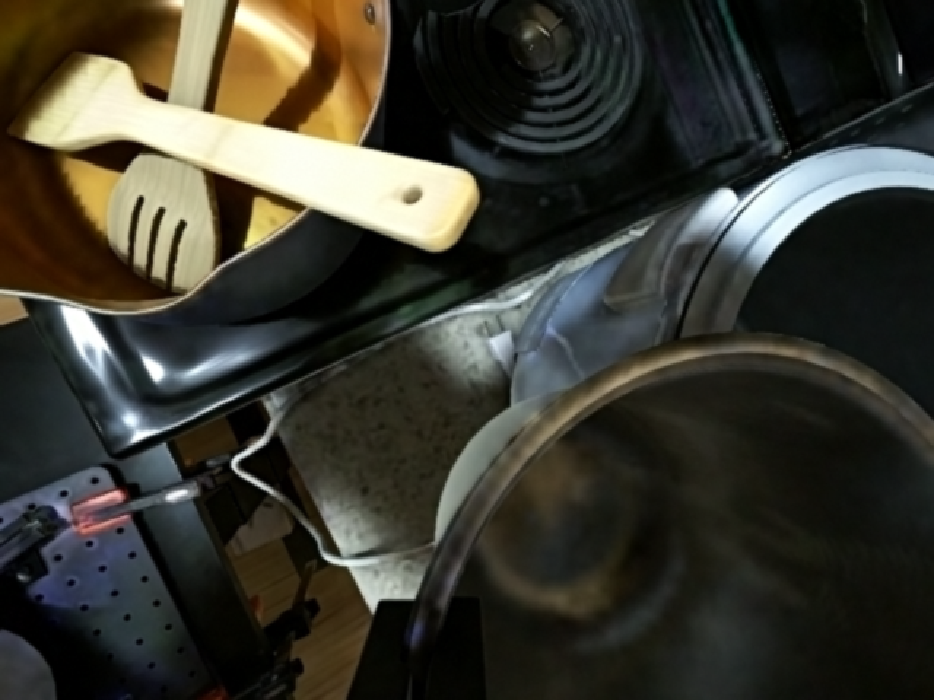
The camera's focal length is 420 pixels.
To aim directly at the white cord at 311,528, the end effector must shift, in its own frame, down.
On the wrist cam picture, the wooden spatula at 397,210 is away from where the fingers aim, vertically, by 95 mm up.
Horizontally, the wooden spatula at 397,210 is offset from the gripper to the left.
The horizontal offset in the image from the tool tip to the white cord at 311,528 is 139 mm left.
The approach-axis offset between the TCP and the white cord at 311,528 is 324 mm.
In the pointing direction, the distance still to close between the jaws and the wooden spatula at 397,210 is 62 mm.
